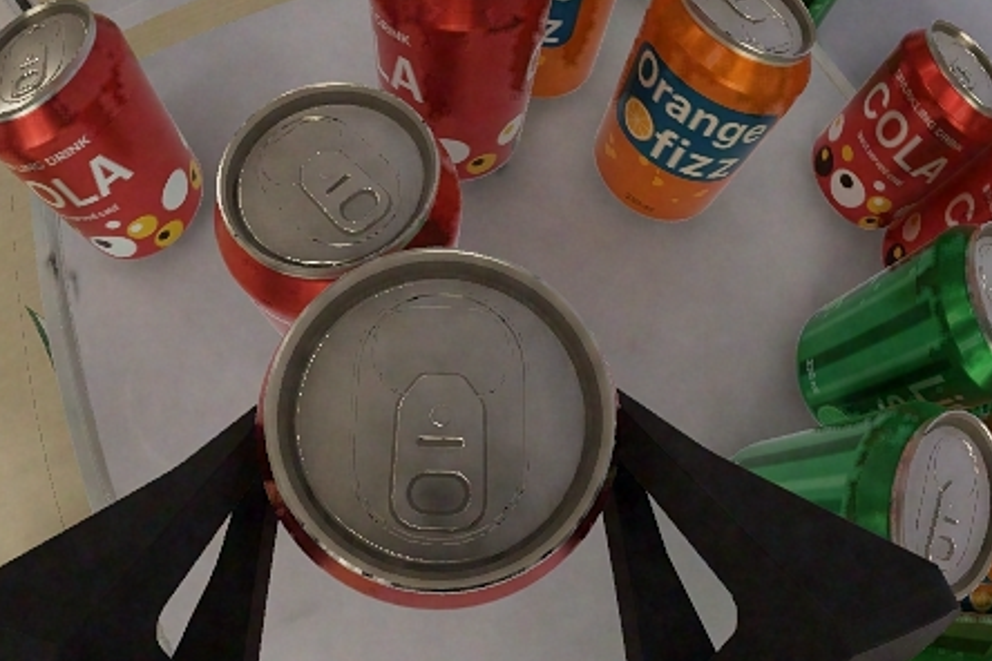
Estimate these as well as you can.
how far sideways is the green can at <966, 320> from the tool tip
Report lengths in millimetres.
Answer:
right: 170 mm
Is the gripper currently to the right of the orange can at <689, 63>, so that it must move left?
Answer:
no
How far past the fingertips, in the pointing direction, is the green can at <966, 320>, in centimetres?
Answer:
about 1.7 cm
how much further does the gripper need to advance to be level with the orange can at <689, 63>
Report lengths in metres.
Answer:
about 0.094 m
